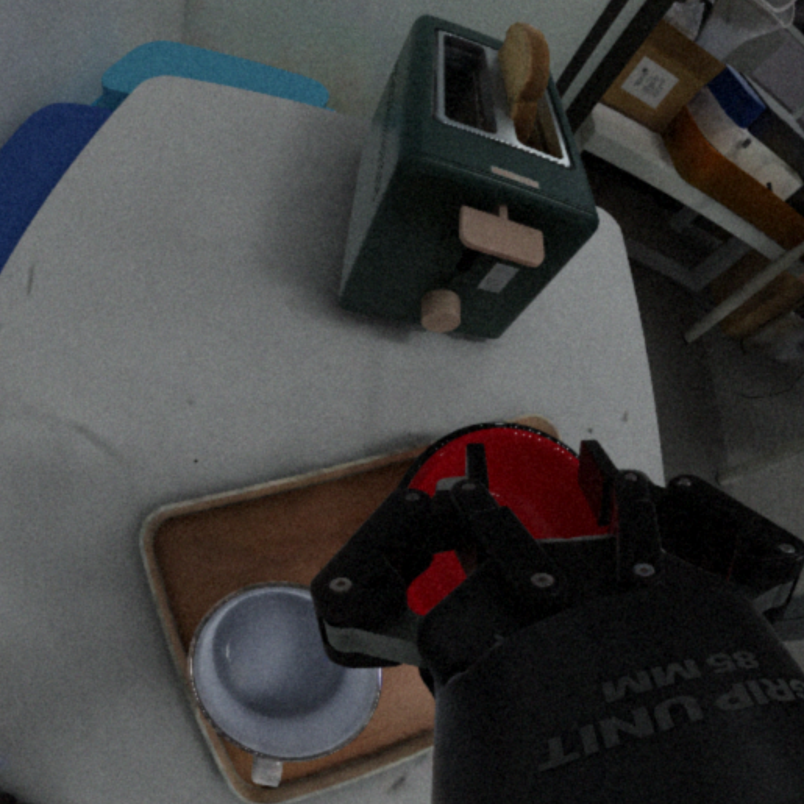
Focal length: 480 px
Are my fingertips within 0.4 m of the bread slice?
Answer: Yes
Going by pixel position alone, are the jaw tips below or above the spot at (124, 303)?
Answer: Below
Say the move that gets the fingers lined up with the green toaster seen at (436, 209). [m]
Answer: Left: 0.045 m and up: 0.113 m
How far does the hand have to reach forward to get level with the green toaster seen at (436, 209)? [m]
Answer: 0.083 m
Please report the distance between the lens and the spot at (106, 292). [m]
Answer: 0.288 m
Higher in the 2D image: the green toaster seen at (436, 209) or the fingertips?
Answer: The green toaster seen at (436, 209)
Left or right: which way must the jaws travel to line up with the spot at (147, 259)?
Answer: Left
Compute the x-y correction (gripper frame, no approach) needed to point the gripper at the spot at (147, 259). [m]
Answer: Left: 0.272 m and up: 0.095 m
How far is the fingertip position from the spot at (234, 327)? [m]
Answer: 0.235 m
